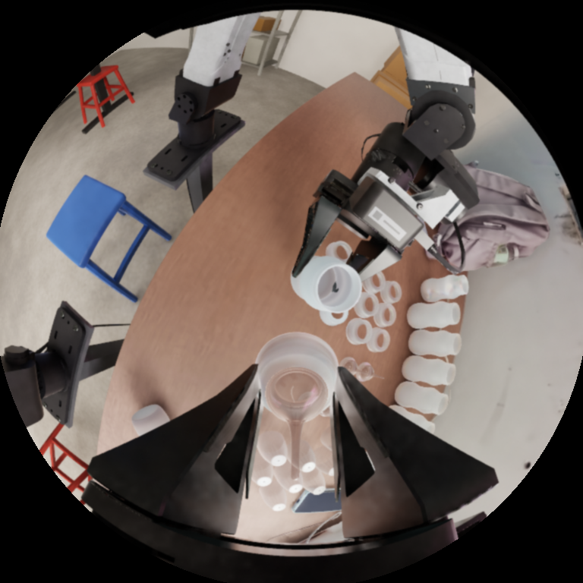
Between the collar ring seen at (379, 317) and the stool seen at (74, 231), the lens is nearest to the collar ring.
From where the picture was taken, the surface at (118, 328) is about 77.0 centimeters away.
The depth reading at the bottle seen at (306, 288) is 16.8 centimeters.
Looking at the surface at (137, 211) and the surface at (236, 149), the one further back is the surface at (236, 149).
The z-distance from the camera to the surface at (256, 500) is 22.6 centimeters.
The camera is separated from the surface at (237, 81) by 16.9 centimeters.
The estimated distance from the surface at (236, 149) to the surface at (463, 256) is 139.6 centimeters.
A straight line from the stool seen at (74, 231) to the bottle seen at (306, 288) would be 78.3 centimeters long.
